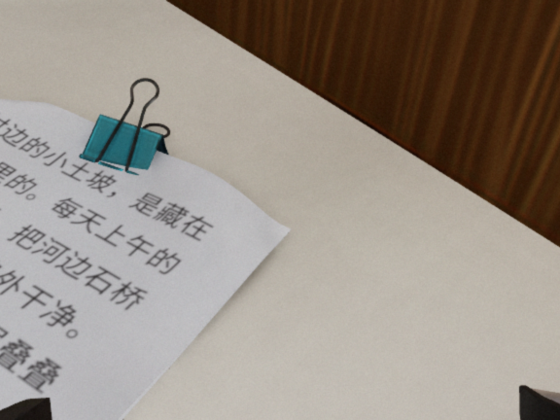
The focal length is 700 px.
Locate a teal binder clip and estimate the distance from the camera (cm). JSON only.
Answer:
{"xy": [137, 149], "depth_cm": 38.8}

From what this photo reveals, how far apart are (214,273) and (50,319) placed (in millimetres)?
78

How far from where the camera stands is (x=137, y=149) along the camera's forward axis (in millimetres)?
388

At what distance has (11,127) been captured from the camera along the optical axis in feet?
1.324

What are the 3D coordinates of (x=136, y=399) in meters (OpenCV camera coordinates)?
(-0.058, 0.077, 0.282)

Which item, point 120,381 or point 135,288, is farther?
point 135,288

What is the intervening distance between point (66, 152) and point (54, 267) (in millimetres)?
90

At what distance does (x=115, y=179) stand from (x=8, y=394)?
139 mm

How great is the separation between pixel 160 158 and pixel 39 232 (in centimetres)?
7.9

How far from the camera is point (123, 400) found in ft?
0.920

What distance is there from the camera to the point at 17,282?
1.056 ft

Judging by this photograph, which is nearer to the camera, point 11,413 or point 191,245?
point 11,413

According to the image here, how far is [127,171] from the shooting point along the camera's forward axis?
15.11 inches

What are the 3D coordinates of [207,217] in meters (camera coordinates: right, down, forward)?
(-0.037, 0.004, 0.358)

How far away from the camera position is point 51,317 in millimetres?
308

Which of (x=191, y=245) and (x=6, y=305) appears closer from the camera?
(x=6, y=305)

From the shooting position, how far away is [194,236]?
1.145 feet

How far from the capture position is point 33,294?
1.041ft
